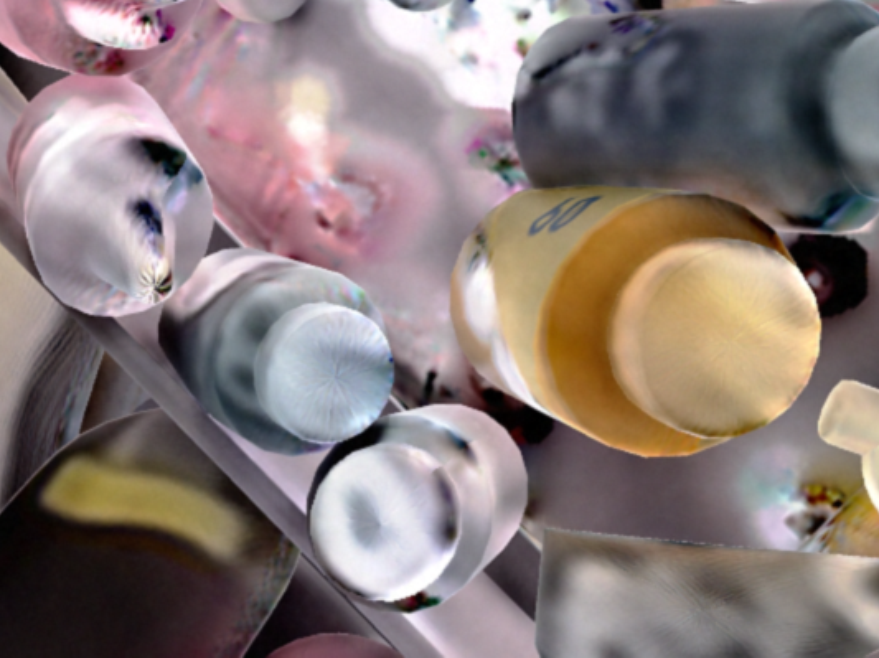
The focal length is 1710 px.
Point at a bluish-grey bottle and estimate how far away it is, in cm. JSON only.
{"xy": [292, 398], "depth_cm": 27.6}
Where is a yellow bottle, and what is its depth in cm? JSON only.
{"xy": [624, 343], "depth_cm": 25.8}
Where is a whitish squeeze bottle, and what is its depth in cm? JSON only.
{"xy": [104, 244], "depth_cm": 27.9}
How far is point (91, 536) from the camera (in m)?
0.334
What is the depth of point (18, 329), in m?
0.400
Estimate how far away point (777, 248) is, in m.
0.274
